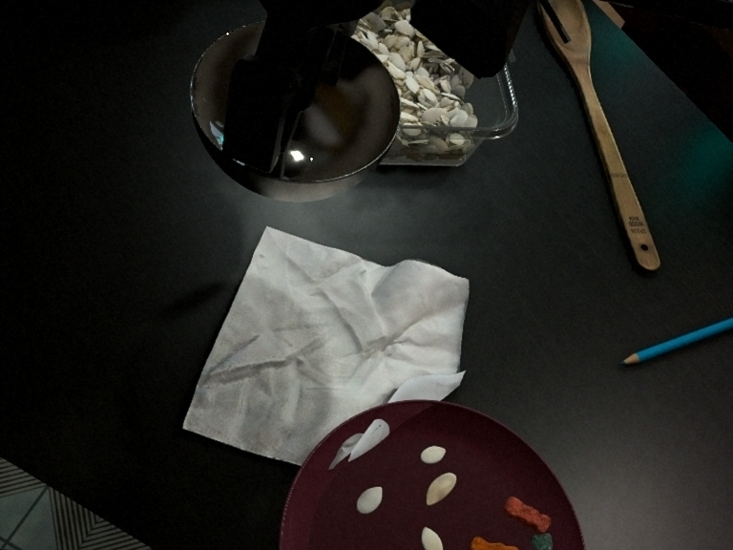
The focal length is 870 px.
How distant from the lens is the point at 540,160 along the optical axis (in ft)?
2.34

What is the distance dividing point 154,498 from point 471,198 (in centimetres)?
32.6

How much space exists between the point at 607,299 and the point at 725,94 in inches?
11.54

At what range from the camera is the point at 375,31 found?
725mm

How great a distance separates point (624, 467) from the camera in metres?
0.58

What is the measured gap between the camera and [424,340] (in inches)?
23.72

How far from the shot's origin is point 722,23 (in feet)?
0.79

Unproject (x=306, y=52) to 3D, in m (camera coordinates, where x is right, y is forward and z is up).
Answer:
(-0.029, 0.427, 0.109)

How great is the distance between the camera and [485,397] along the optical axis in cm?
59.2

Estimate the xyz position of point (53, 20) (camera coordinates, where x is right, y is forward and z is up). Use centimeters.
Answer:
(-24.7, 68.9, 20.1)

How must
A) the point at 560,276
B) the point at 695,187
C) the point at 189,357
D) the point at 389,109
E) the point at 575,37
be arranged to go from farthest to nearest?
the point at 575,37, the point at 695,187, the point at 560,276, the point at 189,357, the point at 389,109

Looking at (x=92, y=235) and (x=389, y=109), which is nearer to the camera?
(x=389, y=109)

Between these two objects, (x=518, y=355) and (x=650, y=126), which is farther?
(x=650, y=126)

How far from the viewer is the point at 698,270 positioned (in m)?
0.69

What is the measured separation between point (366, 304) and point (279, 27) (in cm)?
23.8

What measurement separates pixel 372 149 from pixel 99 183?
21.1 cm

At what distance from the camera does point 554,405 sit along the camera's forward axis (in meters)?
0.60
